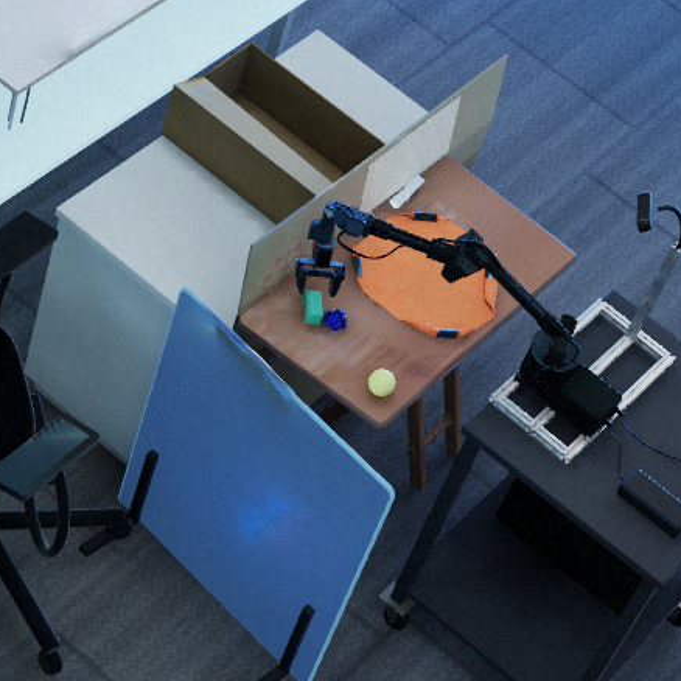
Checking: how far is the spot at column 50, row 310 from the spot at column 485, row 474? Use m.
1.07 meters
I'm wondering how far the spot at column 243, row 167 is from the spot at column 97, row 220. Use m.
0.32 meters
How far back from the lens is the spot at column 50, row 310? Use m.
4.84 meters
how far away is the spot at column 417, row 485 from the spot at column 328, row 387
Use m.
0.84 meters
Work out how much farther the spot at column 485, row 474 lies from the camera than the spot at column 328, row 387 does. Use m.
0.87 meters
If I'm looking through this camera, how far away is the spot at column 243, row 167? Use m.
4.71 meters
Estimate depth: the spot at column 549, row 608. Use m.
4.85 meters
